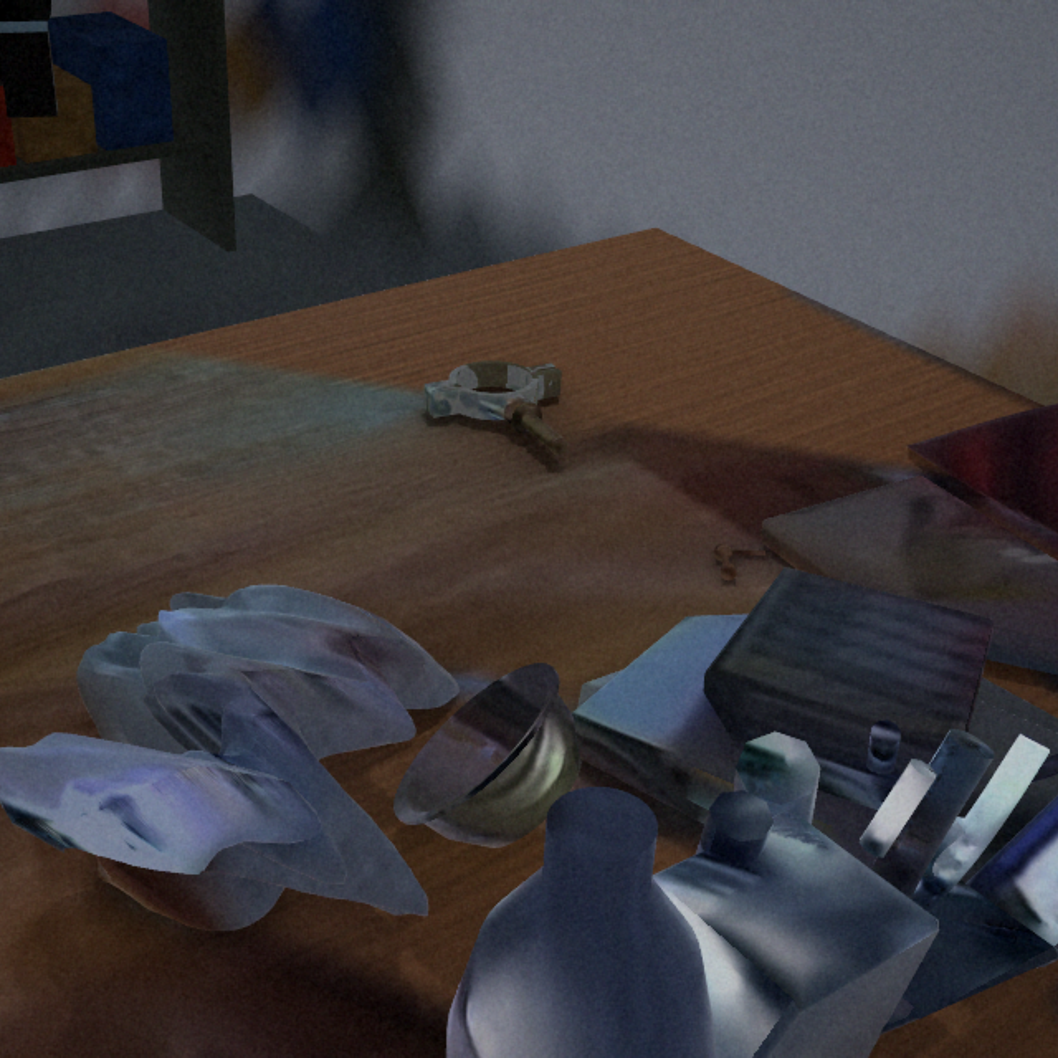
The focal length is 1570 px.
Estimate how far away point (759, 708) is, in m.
0.70
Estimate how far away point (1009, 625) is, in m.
0.82
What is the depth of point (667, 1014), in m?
0.40
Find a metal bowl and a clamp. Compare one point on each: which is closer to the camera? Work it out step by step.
Metal bowl: pixel (506, 777), depth: about 63.1 cm
Clamp: pixel (455, 392), depth: about 102.7 cm
Depths: 63.1 < 102.7
Closer: metal bowl
